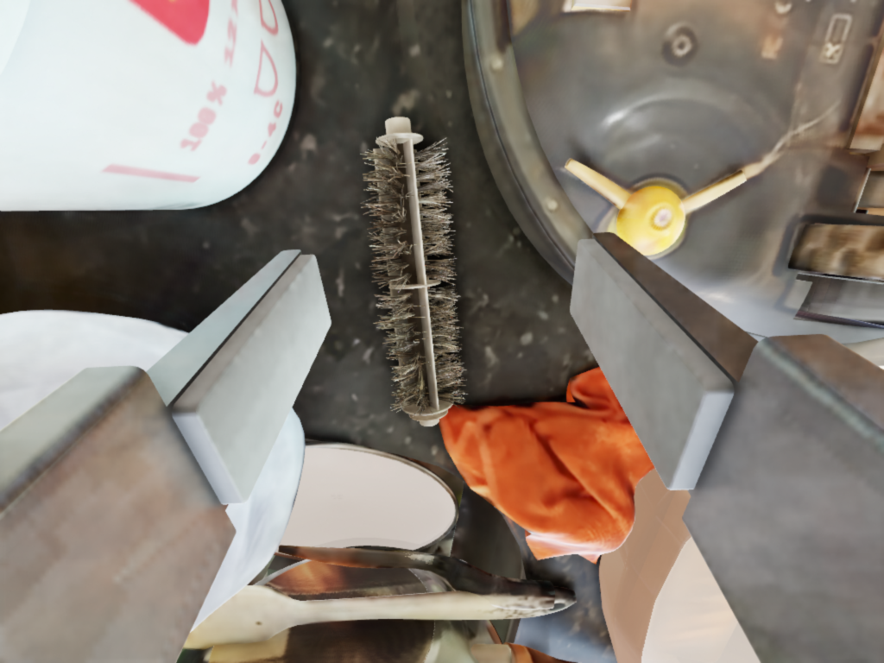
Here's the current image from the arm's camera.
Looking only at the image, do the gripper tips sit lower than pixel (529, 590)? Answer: No.
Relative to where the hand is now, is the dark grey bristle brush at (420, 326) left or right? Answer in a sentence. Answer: Pretty sure it's left.
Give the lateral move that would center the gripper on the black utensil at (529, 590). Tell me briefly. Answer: Probably 6.0 cm to the right.
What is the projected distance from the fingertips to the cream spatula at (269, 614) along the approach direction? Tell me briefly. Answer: About 4.0 cm.
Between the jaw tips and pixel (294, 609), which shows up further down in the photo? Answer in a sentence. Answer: Pixel (294, 609) is further down in the photo.
